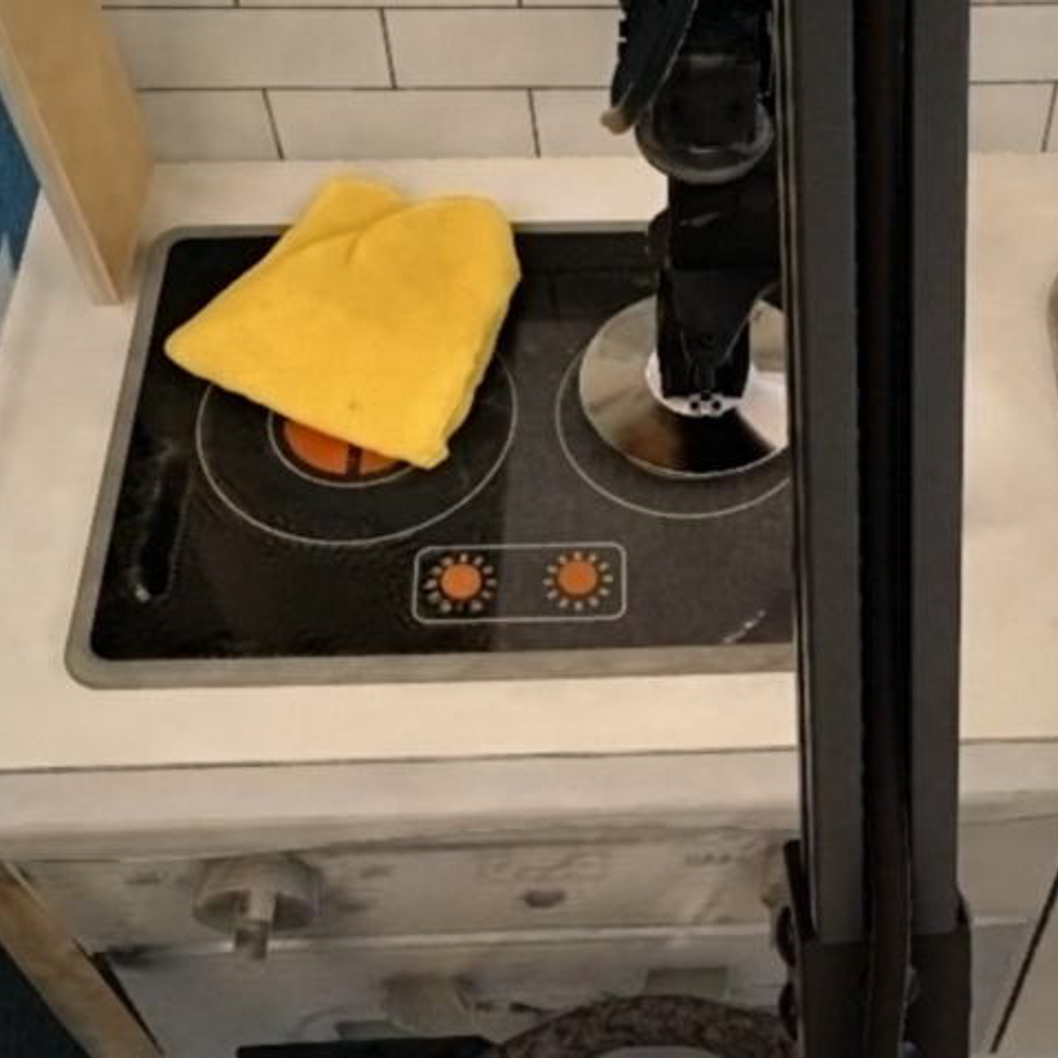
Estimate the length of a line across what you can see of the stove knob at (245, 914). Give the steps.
Real size ≈ 3.9 cm
Edges: (192, 914), (316, 914)
Size in pixels = 316 - 192 = 124 px
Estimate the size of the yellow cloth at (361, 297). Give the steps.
Real size ≈ 9.3 cm
Edges: (262, 258), (493, 351)
Size in pixels = sqrt((493 - 262)^2 + (351 - 258)^2) = 249 px
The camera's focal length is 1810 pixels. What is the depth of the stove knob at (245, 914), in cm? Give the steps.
Distance from the camera = focal length * real size / size in pixels = 1810 * 3.9 / 124 = 56.9 cm
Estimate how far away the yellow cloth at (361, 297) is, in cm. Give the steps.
Distance from the camera = focal length * real size / size in pixels = 1810 * 9.3 / 249 = 67.6 cm
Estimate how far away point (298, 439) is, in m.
0.618
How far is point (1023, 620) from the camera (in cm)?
59.2
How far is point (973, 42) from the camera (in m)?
0.668
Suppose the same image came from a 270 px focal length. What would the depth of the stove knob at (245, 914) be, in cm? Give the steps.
Distance from the camera = focal length * real size / size in pixels = 270 * 3.9 / 124 = 8.5 cm
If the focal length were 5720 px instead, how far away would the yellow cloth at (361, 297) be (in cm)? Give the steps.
Distance from the camera = focal length * real size / size in pixels = 5720 * 9.3 / 249 = 213.6 cm
